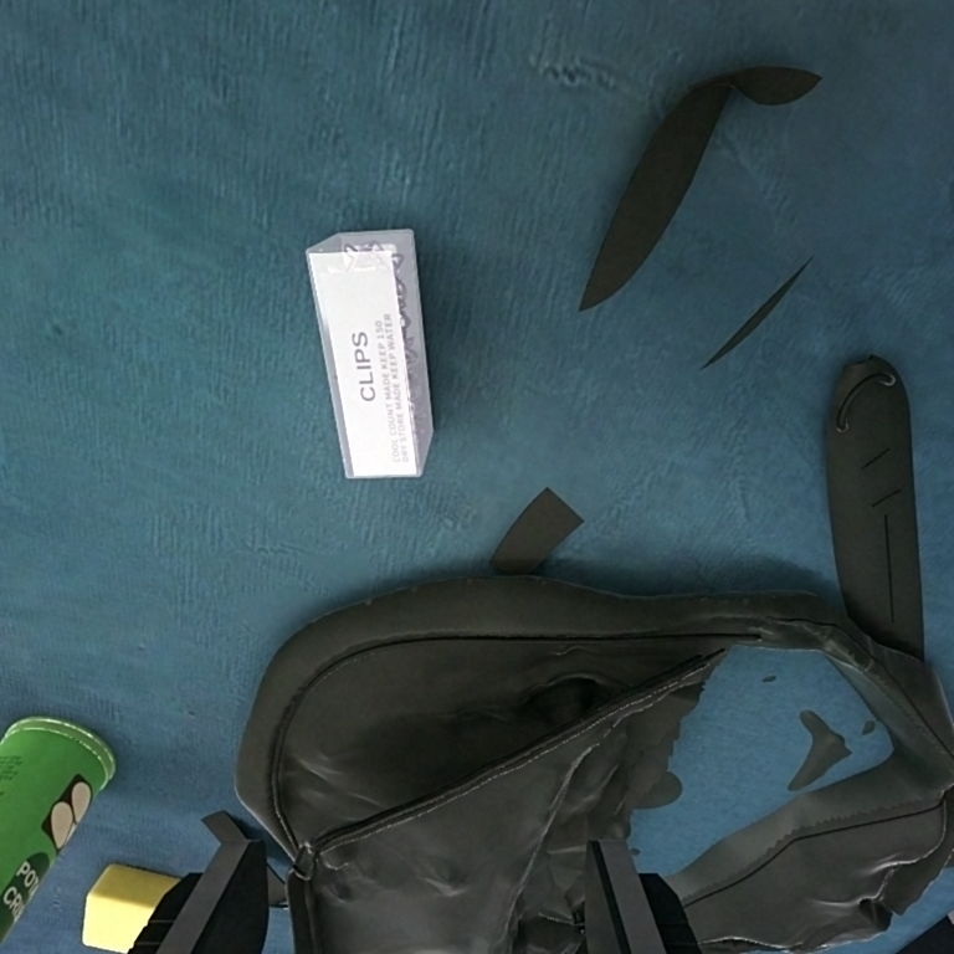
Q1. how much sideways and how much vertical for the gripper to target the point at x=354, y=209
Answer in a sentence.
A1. To aim the arm at the point at x=354, y=209, jog it 3.8 centimeters left and 16.6 centimeters up.

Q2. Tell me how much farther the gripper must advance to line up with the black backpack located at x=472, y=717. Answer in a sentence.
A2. The gripper's remaining advance to be level with the black backpack located at x=472, y=717 is 20.5 centimeters.

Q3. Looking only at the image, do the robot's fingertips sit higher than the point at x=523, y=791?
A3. No.

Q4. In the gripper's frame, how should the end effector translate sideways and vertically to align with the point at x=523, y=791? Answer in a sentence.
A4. Aligning the claw with the point at x=523, y=791 in the gripper frame takes 3.1 centimeters right and 8.9 centimeters down.

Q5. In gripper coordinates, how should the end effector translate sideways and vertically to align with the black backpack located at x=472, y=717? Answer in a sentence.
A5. To center the black backpack located at x=472, y=717 on the tool axis, the gripper moves 0.7 centimeters right and 7.6 centimeters down.

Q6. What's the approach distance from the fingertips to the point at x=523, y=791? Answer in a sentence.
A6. Along the tool axis, the point at x=523, y=791 sits beyond the tool tip by 16.1 centimeters.

